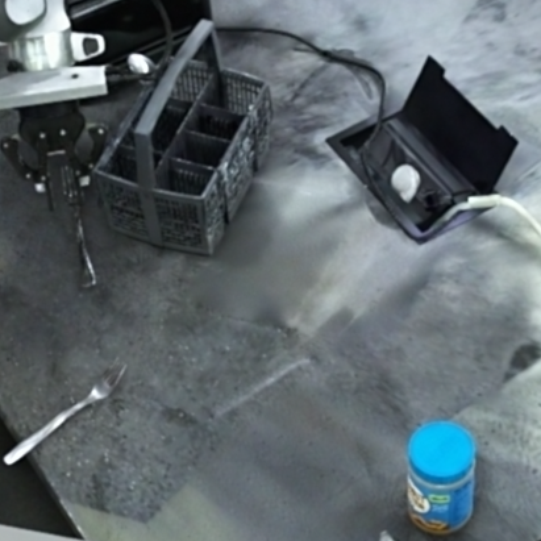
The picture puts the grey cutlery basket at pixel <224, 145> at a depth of 227 centimeters.
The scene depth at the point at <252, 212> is 233 centimeters.
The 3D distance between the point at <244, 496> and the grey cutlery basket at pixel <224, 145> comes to 47 centimeters.
